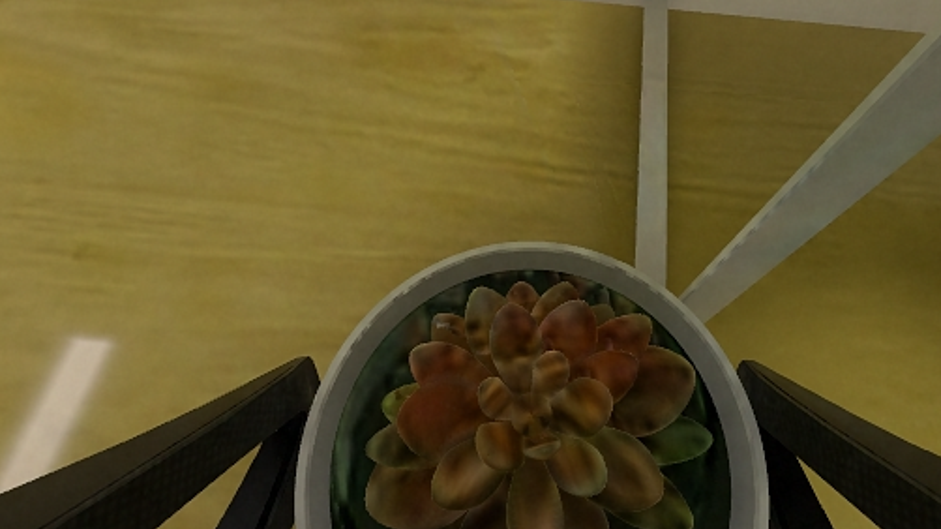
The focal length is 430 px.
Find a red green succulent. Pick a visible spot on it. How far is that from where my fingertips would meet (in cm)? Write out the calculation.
Where the fingertips would meet: at (522, 385), depth ≈ 9.9 cm
Red green succulent: at (572, 430), depth ≈ 7.8 cm
Forward = object depth - fingertip depth = 7.8 - 9.9 = -2.1 cm
Right of the fingertips ≈ 0.9 cm
Down from the fingertips ≈ 0.3 cm
Straight-line distance = √(forward² + right² + down²) = √((-2.1)² + 0.9² + 0.3²) = 2.3 cm
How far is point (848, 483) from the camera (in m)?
0.06
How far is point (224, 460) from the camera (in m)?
0.07
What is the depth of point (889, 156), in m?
0.07
